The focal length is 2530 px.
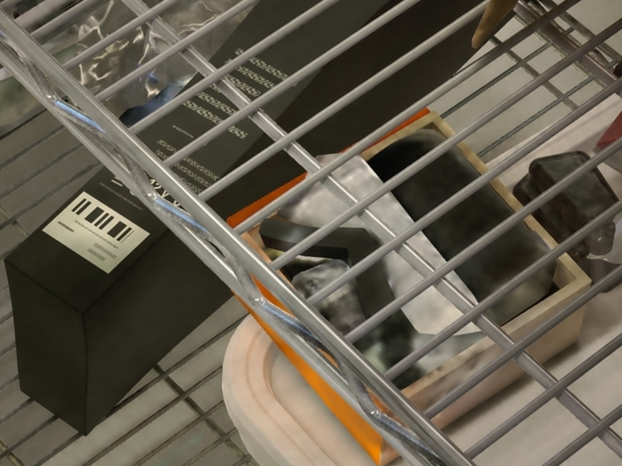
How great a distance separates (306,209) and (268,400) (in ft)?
0.331

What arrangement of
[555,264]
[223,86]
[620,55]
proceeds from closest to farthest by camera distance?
[223,86] → [555,264] → [620,55]

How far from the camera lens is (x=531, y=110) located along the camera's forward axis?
1.820 m

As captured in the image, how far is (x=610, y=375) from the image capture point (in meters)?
1.325

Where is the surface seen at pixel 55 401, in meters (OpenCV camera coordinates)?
(-0.153, 0.101, 1.518)

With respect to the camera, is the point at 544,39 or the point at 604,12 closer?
the point at 544,39

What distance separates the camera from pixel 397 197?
1.315 m

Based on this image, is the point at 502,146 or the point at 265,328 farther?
the point at 502,146

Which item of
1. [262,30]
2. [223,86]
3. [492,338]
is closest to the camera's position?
[492,338]

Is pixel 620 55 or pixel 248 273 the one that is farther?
pixel 620 55

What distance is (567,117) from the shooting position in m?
0.890

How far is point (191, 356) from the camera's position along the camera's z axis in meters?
1.552

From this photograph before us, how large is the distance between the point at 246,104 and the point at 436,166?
423 millimetres

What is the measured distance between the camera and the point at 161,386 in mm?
1691

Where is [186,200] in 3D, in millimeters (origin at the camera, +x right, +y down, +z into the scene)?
(-43, -11, 872)

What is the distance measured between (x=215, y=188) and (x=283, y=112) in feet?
2.066

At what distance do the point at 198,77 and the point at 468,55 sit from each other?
0.749ft

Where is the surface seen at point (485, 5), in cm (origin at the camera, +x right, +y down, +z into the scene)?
(6.4, -8.3, 92.4)

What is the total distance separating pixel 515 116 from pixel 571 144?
40.9 cm

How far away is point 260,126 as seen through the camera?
2.961ft

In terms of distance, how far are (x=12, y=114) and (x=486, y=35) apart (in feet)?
2.502

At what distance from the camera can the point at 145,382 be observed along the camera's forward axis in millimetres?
1694

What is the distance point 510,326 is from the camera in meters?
1.274
